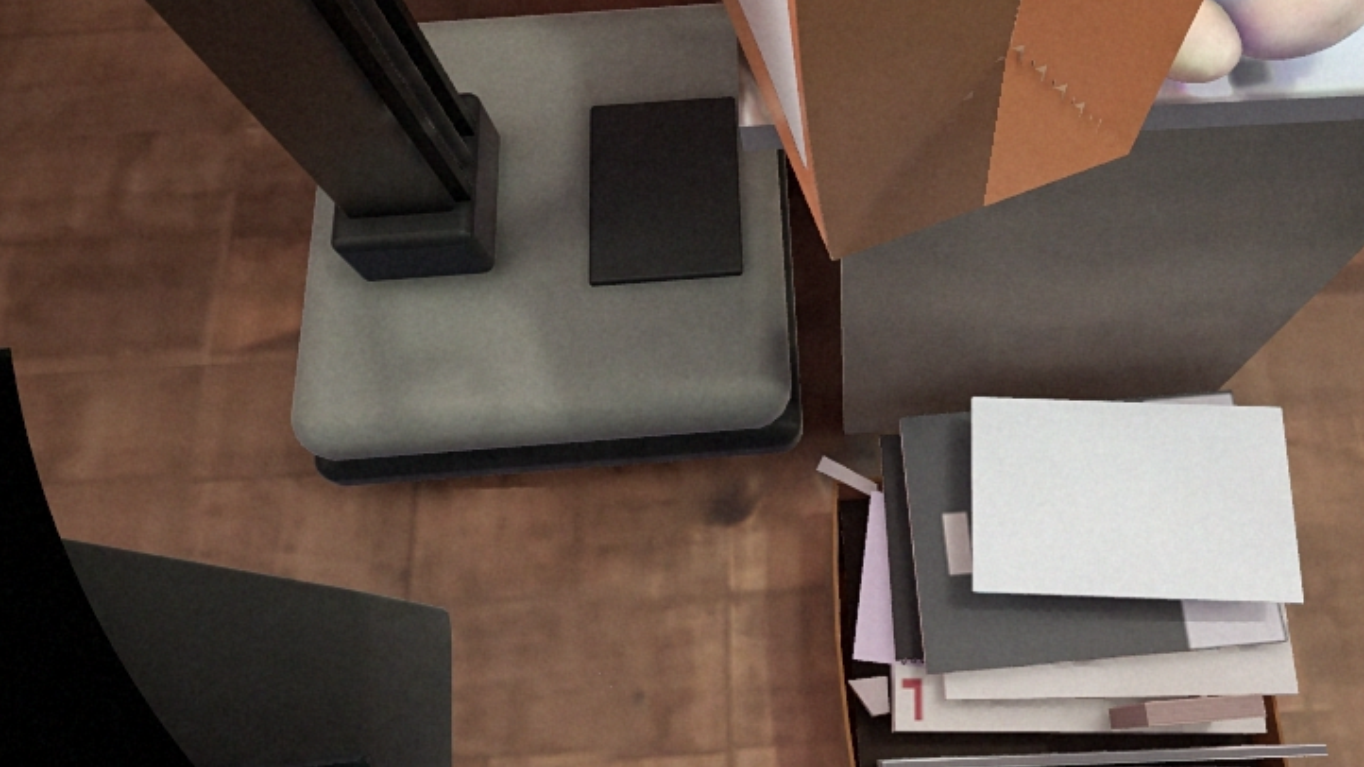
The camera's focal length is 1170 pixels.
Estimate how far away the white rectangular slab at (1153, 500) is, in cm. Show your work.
Real size ≈ 26.3 cm
Opposite edges: (971, 494), (1292, 505)
Apparent size = √((1292 - 971)² + (505 - 494)²) = 321 px
Depth = focal length × real size / apparent size = 1170 × 26.3 / 321 = 95.9 cm
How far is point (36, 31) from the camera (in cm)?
148.0
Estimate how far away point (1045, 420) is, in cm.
98.6
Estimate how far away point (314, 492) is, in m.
1.250
